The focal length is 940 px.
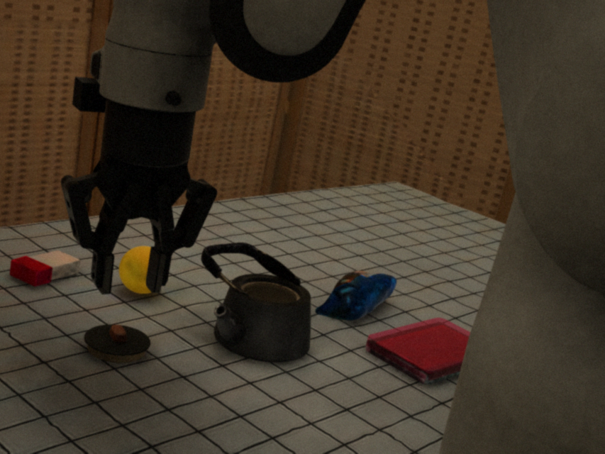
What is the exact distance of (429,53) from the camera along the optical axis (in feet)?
5.752

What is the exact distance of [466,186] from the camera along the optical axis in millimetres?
1775

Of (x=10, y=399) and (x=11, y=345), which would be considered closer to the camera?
(x=10, y=399)

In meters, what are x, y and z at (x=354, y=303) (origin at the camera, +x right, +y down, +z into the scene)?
(0.056, 0.083, 1.009)

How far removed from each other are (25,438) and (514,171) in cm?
51.0

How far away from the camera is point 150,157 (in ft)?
2.497

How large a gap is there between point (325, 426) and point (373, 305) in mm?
261

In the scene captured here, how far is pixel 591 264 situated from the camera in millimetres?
292

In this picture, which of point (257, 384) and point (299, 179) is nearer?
point (257, 384)

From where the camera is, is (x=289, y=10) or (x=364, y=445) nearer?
(x=289, y=10)

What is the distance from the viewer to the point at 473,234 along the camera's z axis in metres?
1.431

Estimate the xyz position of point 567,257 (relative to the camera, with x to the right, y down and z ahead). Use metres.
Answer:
(0.084, 0.010, 0.298)

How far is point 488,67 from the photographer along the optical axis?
171.3 cm

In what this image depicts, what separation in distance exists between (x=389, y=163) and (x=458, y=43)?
26.4cm

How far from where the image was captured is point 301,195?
145.3cm

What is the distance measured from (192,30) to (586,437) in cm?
48.0

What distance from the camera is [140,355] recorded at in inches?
33.18
